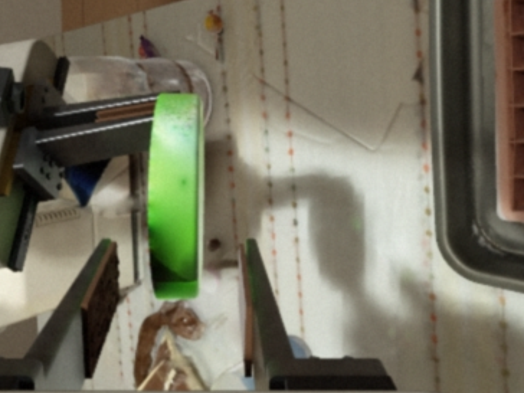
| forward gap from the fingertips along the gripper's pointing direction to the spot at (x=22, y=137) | 9 cm |
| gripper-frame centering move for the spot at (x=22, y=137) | 9 cm left and 3 cm up |
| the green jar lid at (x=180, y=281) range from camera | 22 cm |
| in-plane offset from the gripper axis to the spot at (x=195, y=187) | 1 cm right and 3 cm up |
